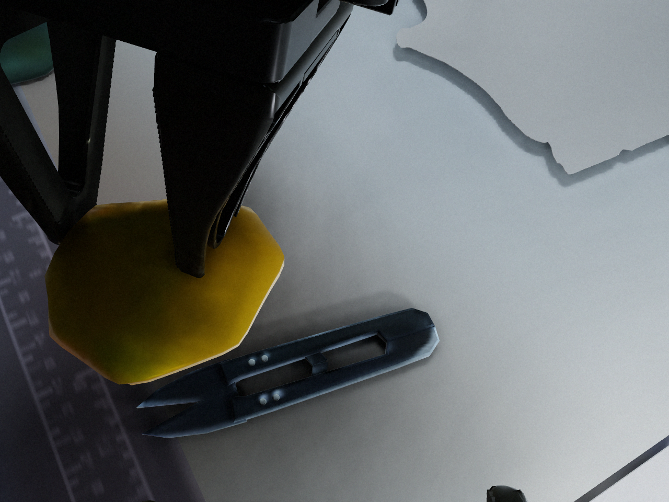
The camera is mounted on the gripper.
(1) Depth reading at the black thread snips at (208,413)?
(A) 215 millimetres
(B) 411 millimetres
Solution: A
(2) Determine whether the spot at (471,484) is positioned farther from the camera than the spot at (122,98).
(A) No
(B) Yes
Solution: A
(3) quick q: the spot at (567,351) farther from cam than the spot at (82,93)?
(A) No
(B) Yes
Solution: B
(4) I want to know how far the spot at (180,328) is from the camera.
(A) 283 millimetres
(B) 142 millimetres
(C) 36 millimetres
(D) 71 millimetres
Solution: B
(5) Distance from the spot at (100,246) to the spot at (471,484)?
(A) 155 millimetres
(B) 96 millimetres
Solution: A
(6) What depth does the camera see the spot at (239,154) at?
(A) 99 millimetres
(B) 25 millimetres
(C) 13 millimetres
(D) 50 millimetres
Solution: A
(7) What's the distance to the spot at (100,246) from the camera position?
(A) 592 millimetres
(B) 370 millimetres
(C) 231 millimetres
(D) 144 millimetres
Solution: D
